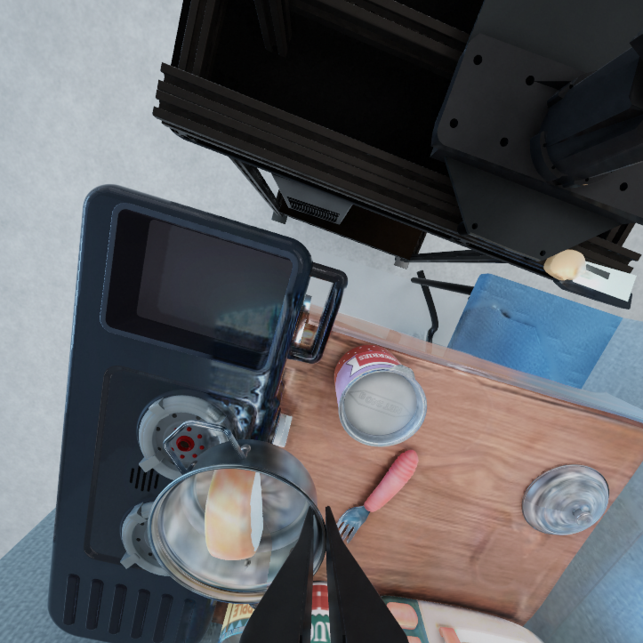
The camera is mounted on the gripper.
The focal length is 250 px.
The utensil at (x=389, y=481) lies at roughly 0.264 m from the camera.
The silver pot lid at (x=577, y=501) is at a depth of 0.273 m.
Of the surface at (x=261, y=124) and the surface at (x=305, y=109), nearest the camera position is the surface at (x=261, y=124).
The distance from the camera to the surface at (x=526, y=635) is 0.316 m.
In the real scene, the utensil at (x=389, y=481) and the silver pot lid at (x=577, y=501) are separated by 0.197 m, point to point.
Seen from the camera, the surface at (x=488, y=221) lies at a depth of 0.221 m.
